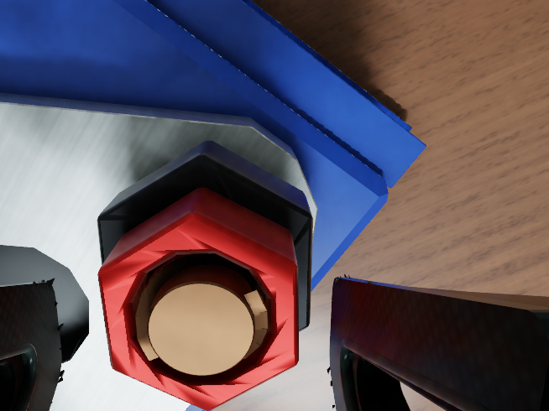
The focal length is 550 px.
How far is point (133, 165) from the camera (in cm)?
11.9
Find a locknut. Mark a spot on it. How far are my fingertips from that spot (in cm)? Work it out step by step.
Where the fingertips would meet: pixel (194, 323), depth ≈ 9.1 cm
Locknut: pixel (230, 239), depth ≈ 7.9 cm
Forward = object depth - fingertip depth = 7.9 - 9.1 = -1.2 cm
Right of the fingertips ≈ 0.6 cm
Down from the fingertips ≈ -1.4 cm
Distance = sqrt(forward^2 + right^2 + down^2) = sqrt((-1.2)^2 + 0.6^2 + (-1.4)^2) = 1.9 cm
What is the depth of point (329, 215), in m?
0.139
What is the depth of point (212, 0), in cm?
12.7
